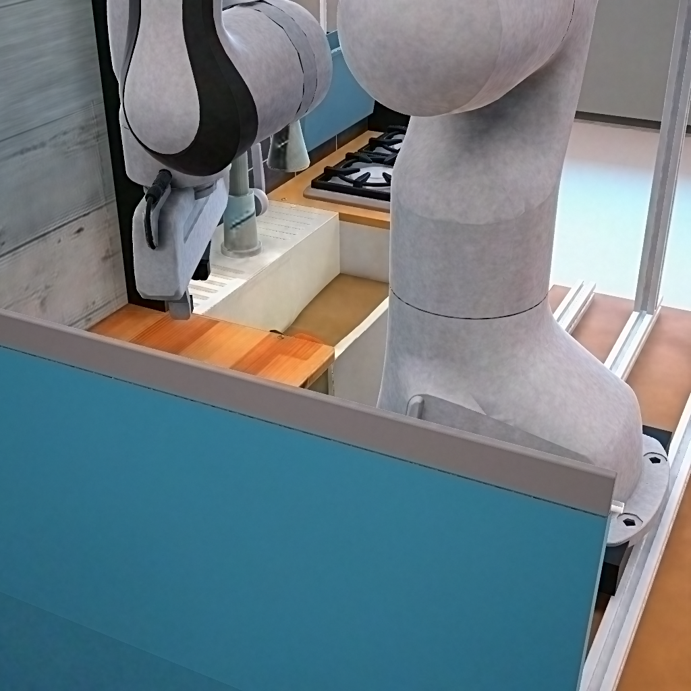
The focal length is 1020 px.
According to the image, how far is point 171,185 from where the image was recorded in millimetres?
824

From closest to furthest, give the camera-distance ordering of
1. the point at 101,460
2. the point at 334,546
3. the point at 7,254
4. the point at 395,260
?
the point at 334,546 < the point at 101,460 < the point at 395,260 < the point at 7,254

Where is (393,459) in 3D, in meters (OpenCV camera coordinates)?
(0.025, 0.060, 0.535)

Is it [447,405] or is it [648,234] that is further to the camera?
[648,234]

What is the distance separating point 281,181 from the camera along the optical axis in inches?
55.50

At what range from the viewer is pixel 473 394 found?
67.8cm

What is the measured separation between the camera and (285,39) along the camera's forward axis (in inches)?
28.73

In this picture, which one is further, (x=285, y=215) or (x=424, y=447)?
(x=285, y=215)

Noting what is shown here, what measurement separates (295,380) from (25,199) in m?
0.297

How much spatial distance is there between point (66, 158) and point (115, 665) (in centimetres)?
49.2

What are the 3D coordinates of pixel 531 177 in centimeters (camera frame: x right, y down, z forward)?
(11.6, -10.5, 63.5)

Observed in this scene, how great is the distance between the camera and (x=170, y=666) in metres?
0.657

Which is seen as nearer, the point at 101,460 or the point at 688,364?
the point at 101,460

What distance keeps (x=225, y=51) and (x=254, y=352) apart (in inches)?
15.29

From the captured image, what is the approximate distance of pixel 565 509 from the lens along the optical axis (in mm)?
498

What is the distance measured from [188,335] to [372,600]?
0.522 m

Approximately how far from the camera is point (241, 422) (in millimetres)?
572

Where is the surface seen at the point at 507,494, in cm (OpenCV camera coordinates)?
(8.1, 7.5, 51.1)

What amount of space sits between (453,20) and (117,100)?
0.557 m

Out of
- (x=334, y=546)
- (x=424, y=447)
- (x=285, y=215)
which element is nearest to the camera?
(x=424, y=447)

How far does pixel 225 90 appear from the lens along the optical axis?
0.668 metres

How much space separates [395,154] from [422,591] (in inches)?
37.93

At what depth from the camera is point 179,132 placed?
26.67 inches
